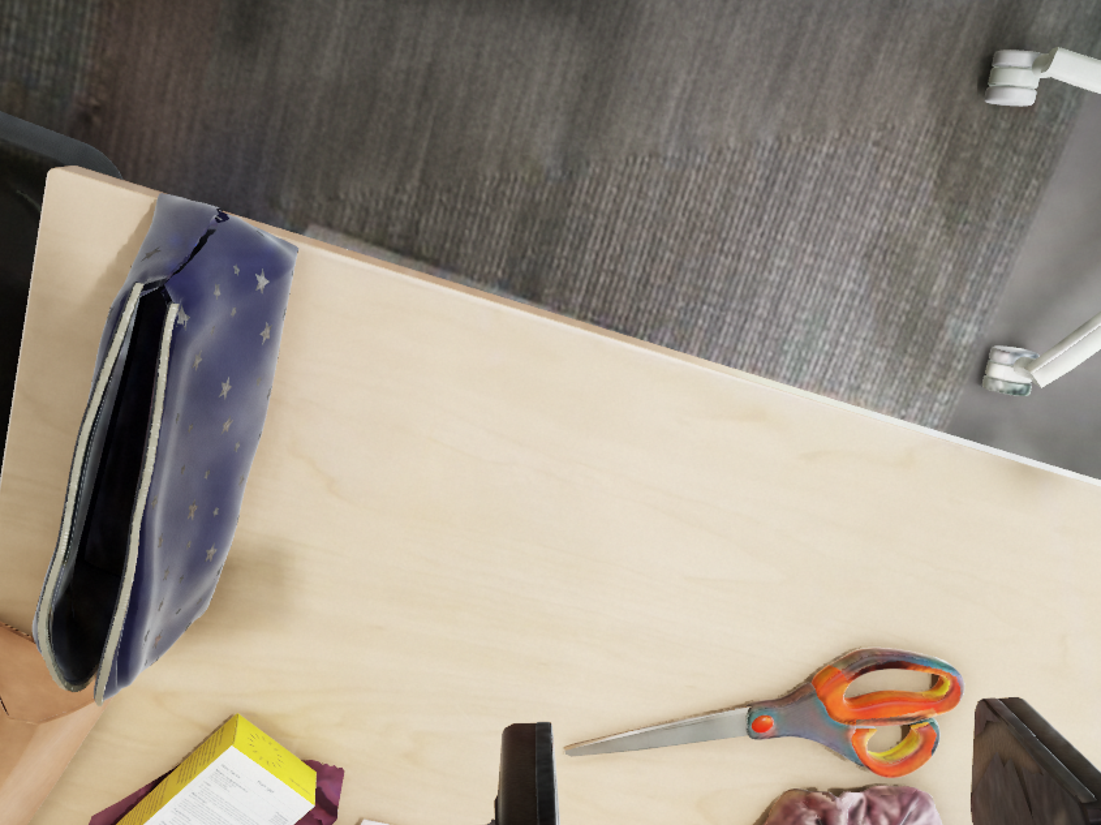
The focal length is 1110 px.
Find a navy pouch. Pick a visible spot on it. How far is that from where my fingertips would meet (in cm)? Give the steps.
Where the fingertips would meet: pixel (759, 750), depth: about 17.2 cm
Navy pouch: pixel (189, 369), depth: about 37.9 cm
Ahead = object depth - fingertip depth = 37.9 - 17.2 = 20.7 cm
Right of the fingertips: about -16.3 cm
Down from the fingertips: about -9.4 cm
Distance = sqrt(ahead^2 + right^2 + down^2) = sqrt(20.7^2 + (-16.3)^2 + (-9.4)^2) = 28.0 cm
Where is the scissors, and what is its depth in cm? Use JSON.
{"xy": [809, 701], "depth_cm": 57.7}
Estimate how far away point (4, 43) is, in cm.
107.0
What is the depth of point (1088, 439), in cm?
141.8
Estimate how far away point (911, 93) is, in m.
1.226
